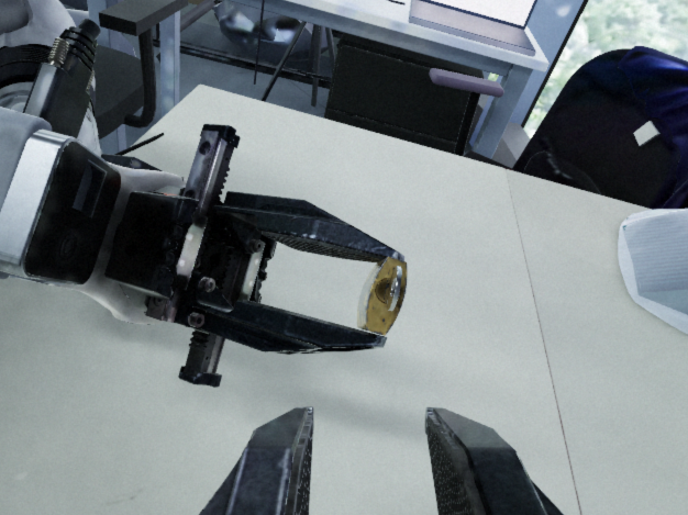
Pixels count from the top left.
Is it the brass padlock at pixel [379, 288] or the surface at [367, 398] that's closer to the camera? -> The brass padlock at pixel [379, 288]
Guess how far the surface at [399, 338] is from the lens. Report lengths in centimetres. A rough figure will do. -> Roughly 37 cm
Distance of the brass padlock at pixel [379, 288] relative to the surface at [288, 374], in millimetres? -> Roughly 186 mm
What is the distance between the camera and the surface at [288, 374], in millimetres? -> Roughly 324 mm
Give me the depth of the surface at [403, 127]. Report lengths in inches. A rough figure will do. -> Roughly 59 in
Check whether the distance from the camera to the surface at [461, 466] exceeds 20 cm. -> No
